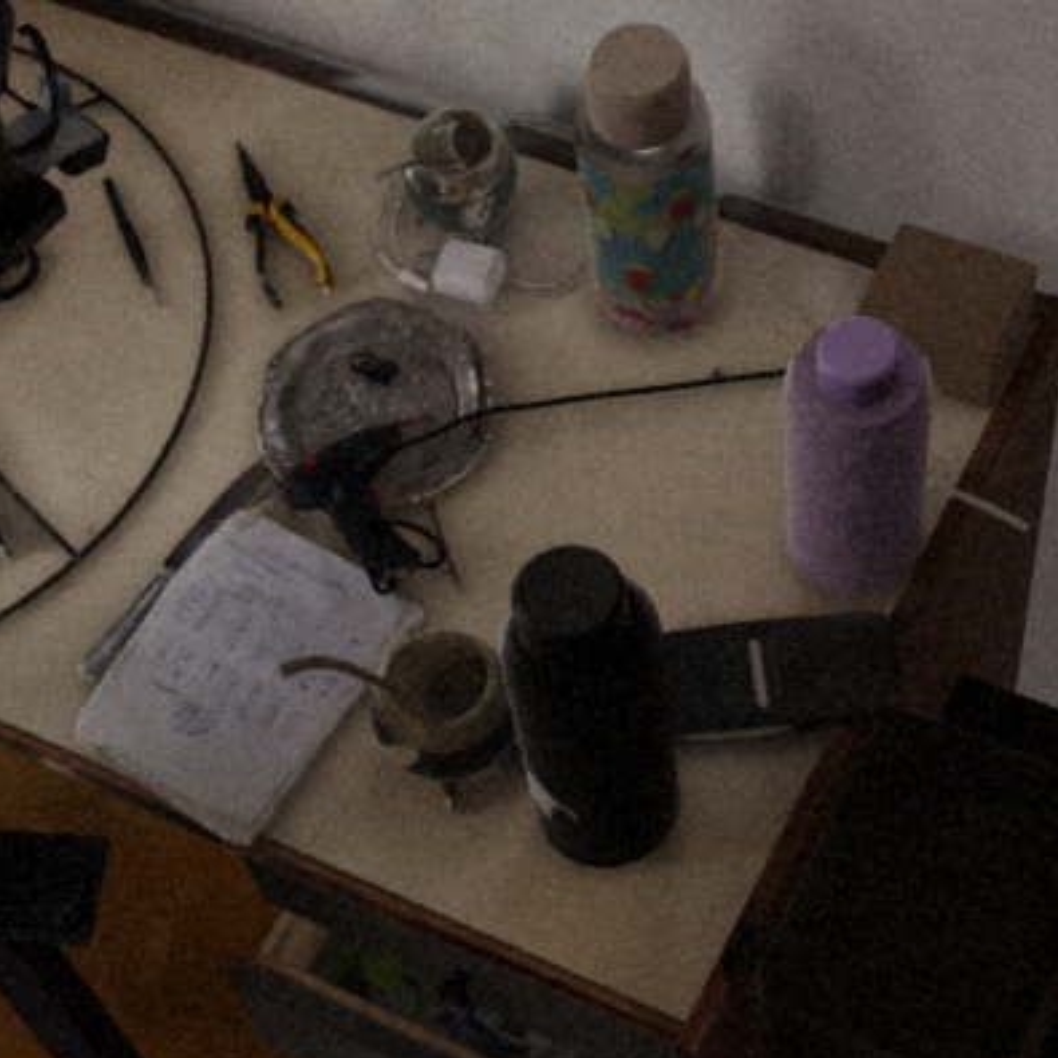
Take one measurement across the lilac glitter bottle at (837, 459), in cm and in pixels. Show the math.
Actual span ~ 9.2 cm
Opposite edges: (785, 459), (926, 459)
Span in pixels = 926 - 785 = 141 px
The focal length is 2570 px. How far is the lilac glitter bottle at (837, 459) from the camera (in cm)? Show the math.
Distance = focal length * actual span / span in pixels = 2570 * 9.2 / 141 = 167.7 cm
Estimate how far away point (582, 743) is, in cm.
159.2
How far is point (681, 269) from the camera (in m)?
1.871
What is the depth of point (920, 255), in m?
1.849
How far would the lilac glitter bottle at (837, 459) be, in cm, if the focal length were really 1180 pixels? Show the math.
Distance = focal length * actual span / span in pixels = 1180 * 9.2 / 141 = 77.0 cm
